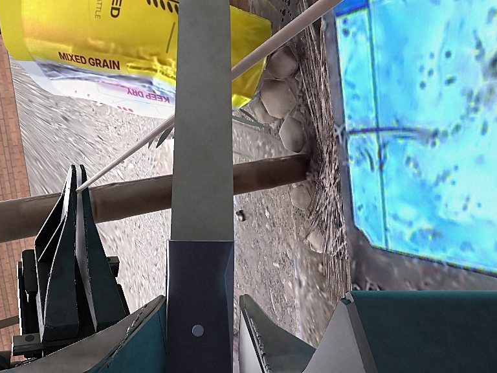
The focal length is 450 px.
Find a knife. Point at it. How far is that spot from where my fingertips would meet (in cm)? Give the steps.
Where the fingertips would meet: at (202, 290), depth ~ 13.4 cm
Knife: at (200, 160), depth ~ 13.6 cm
Ahead = object depth - fingertip depth = 13.6 - 13.4 = 0.2 cm
Right of the fingertips ~ -0.1 cm
Down from the fingertips ~ -3.9 cm
Distance = sqrt(ahead**2 + right**2 + down**2) = sqrt(0.2**2 + (-0.1)**2 + (-3.9)**2) = 3.9 cm
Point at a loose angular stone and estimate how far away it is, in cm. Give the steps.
Location: (298, 192)
Edges: (294, 187), (306, 209)
Span in the image = sqrt((306 - 294)**2 + (209 - 187)**2) = 25 px
Physical span ~ 6.5 cm
Distance = focal length * physical span / span in the image = 450 * 6.5 / 25 = 117.0 cm
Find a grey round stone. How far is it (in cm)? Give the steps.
Location: (279, 67)
Edges: (267, 71), (295, 57)
Span in the image = sqrt((295 - 267)**2 + (71 - 57)**2) = 31 px
Physical span ~ 7.7 cm
Distance = focal length * physical span / span in the image = 450 * 7.7 / 31 = 111.8 cm
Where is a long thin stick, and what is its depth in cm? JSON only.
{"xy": [269, 45], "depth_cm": 12.2}
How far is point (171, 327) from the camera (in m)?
0.13
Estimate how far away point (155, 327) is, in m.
0.11
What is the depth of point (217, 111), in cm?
13.7
